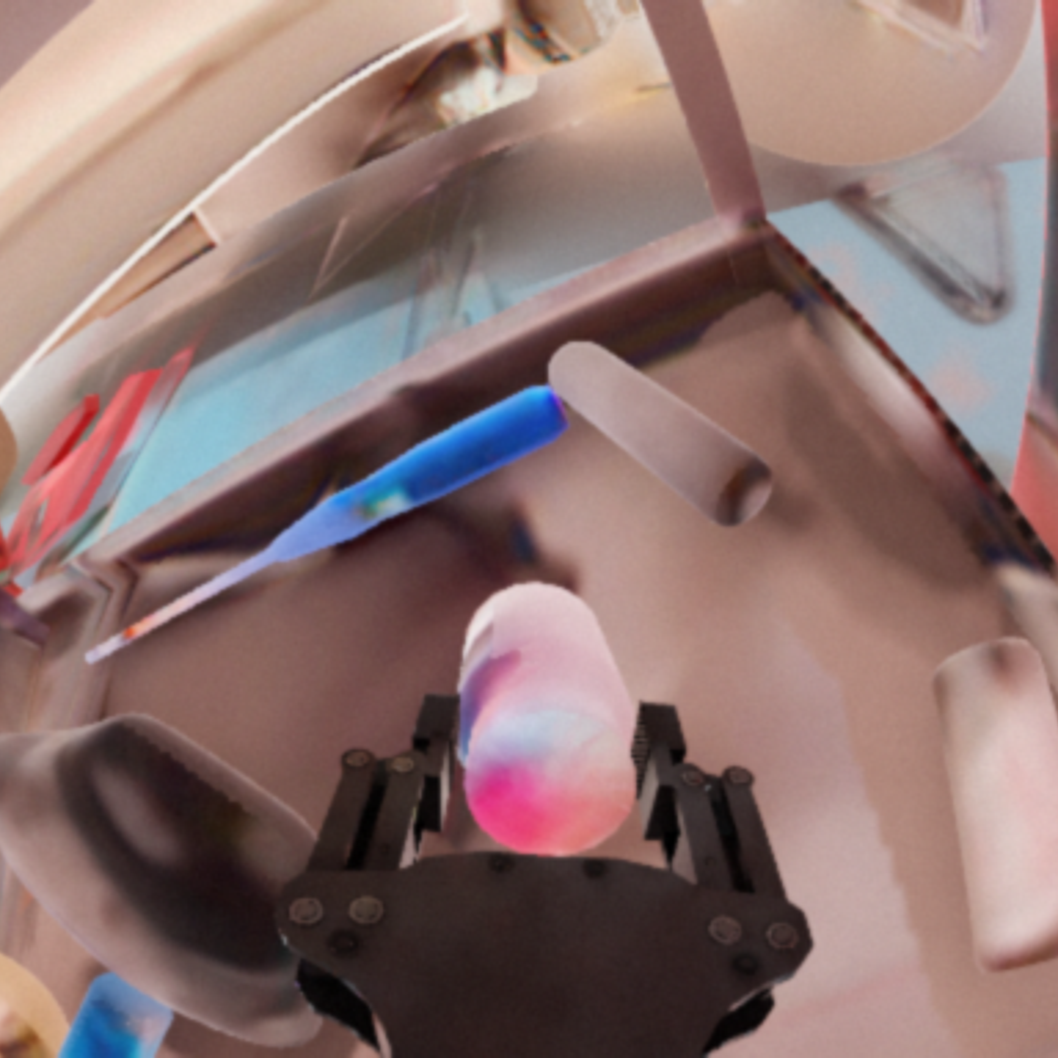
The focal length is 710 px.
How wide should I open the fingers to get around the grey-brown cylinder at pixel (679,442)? The grey-brown cylinder at pixel (679,442) has a width of 3.2 centimeters.
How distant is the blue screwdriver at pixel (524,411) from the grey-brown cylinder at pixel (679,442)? A string stretched from the grey-brown cylinder at pixel (679,442) to the blue screwdriver at pixel (524,411) would measure 9.1 centimeters.
